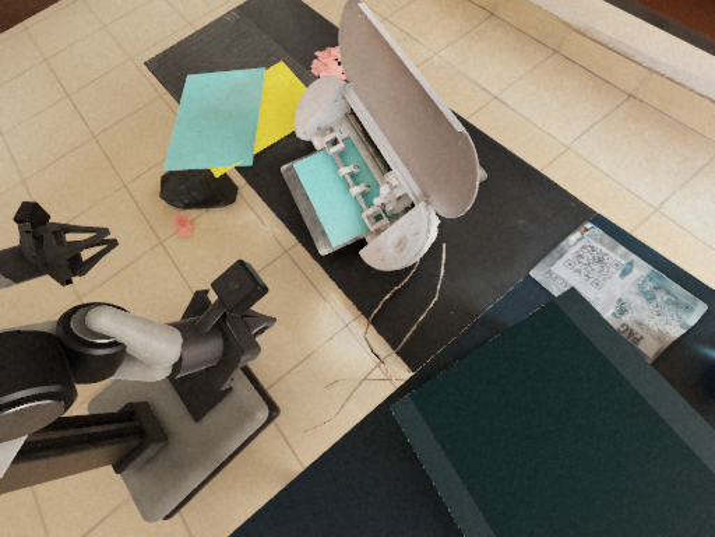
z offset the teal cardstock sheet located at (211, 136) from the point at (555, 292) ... 0.20m
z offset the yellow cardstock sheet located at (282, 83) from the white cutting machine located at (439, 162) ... 0.32m
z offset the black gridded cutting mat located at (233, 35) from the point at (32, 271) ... 0.37m
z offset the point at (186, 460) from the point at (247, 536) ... 0.52m
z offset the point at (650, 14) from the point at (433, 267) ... 0.50m
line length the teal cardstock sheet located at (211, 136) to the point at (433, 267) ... 0.59m
